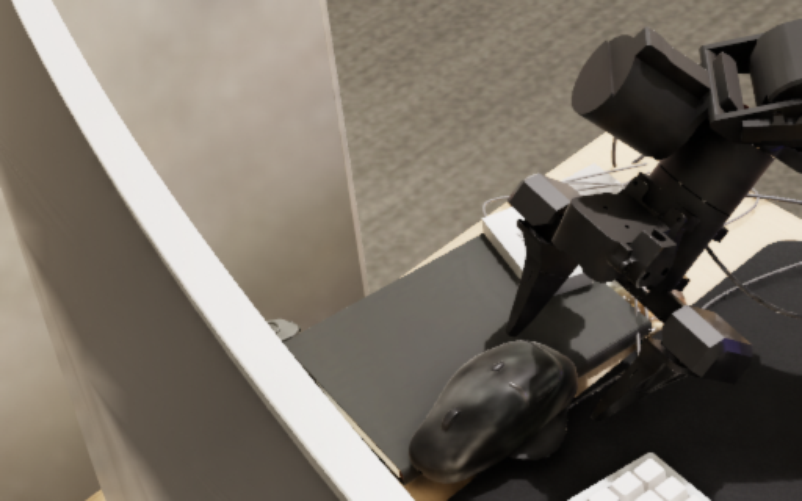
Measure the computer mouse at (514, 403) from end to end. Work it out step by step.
Actual size ≈ 11.2 cm
Edges: (417, 430), (577, 386)
Apparent size = √((577 - 417)² + (430 - 386)²) = 166 px
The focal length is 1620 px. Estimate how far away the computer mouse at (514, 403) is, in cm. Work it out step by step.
Distance = focal length · actual size / apparent size = 1620 · 11.2 / 166 = 109.3 cm
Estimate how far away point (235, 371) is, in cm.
47.9
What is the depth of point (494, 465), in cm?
106.1
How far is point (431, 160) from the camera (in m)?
2.46
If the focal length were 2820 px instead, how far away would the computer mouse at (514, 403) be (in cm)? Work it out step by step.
Distance = focal length · actual size / apparent size = 2820 · 11.2 / 166 = 190.3 cm
